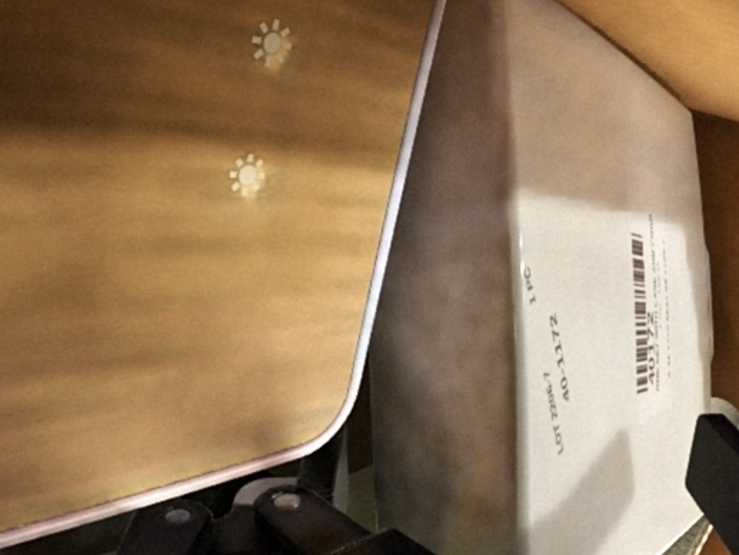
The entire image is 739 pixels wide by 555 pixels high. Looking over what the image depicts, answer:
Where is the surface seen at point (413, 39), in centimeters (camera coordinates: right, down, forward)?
(0.6, -3.6, 9.5)

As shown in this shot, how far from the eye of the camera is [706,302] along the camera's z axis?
21.2cm

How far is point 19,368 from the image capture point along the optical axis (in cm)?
6.8

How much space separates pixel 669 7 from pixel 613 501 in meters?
0.12

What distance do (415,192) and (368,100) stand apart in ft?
0.16

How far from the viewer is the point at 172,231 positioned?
0.255ft

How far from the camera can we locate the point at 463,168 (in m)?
0.13

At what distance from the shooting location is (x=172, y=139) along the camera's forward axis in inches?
2.89

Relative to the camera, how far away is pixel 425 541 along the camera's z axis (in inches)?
5.25

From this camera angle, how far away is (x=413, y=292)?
139mm

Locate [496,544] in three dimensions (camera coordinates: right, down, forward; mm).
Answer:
(25, 52, 121)

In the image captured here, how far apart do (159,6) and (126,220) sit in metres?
0.02

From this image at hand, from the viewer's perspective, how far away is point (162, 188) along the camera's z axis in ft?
0.24

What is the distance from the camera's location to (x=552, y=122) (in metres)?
0.14

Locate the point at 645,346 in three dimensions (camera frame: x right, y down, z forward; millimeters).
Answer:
(74, 18, 165)

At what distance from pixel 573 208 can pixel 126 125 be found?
0.10m

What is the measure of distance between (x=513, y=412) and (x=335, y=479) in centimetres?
3.6
